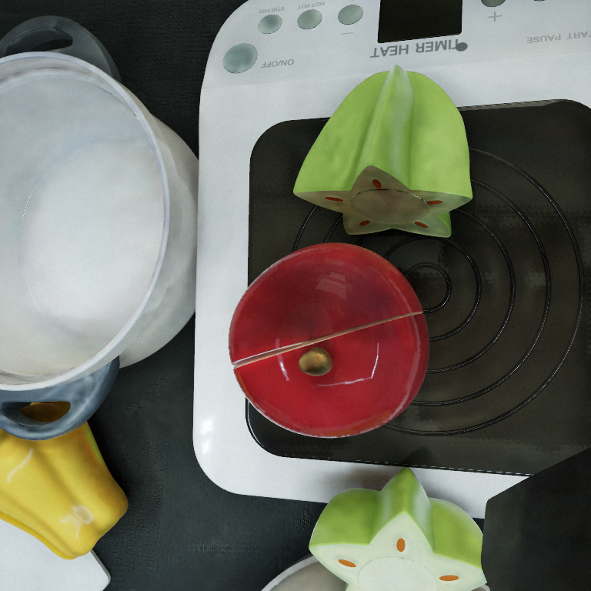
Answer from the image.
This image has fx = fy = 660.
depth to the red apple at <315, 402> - 6.4 inches.
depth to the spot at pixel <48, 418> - 9.6 inches.
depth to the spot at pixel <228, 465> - 8.9 inches.
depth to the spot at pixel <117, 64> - 11.2 inches.
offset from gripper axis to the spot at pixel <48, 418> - Left by 3.3 inches and down by 2.0 inches.
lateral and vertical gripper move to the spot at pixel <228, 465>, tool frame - Left by 0.6 inches and down by 2.3 inches.
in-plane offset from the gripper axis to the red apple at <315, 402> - Right by 0.5 inches and down by 0.4 inches.
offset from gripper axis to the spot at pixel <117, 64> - Left by 2.7 inches and up by 3.0 inches.
